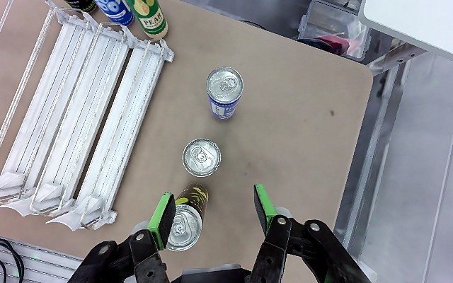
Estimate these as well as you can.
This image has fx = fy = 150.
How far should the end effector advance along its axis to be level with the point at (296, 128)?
7.8 inches.

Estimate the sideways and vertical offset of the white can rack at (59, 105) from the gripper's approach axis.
12.5 inches left, 2.4 inches up.

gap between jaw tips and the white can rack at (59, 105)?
15.2 inches.

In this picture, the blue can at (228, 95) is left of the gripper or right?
Right.

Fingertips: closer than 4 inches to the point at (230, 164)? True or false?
False.

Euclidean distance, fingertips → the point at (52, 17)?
15.1 inches.

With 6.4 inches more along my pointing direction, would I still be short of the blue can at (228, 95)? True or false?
False.

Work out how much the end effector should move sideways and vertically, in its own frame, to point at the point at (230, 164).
1.3 inches right, 2.5 inches down.

